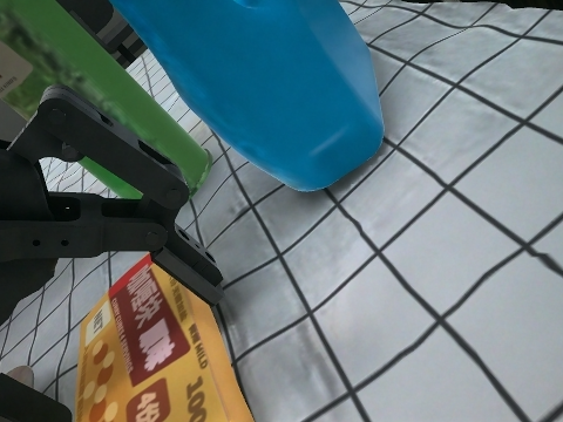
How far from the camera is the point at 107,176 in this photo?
0.35 m

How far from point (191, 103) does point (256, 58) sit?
0.126ft

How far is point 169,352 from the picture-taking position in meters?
0.22

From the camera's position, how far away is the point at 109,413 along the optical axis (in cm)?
21.8

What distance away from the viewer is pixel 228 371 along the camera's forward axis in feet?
0.69

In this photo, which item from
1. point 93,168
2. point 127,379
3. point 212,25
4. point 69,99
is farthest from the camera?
point 93,168

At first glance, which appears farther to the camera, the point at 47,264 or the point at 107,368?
the point at 107,368

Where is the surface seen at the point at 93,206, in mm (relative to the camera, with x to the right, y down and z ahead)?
(-72, -2, 206)

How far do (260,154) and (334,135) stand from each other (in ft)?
0.11

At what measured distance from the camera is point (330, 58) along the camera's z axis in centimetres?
23.0

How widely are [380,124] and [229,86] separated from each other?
0.08m

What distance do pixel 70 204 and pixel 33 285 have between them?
0.112 ft

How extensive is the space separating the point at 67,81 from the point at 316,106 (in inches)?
6.53

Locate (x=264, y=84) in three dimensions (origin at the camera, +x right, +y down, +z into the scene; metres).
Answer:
(-0.007, -0.052, 0.217)

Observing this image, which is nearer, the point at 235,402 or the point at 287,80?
the point at 235,402

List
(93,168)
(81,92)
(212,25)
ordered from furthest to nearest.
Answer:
(93,168)
(81,92)
(212,25)

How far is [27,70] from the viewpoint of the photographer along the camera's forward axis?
30.2 cm

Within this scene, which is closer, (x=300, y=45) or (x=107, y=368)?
(x=300, y=45)

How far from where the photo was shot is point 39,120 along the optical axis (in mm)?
174

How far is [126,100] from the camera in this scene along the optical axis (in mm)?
333

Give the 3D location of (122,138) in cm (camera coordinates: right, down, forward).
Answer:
(-5.5, -2.5, 18.6)

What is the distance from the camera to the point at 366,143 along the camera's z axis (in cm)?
24.9

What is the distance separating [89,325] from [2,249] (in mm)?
118
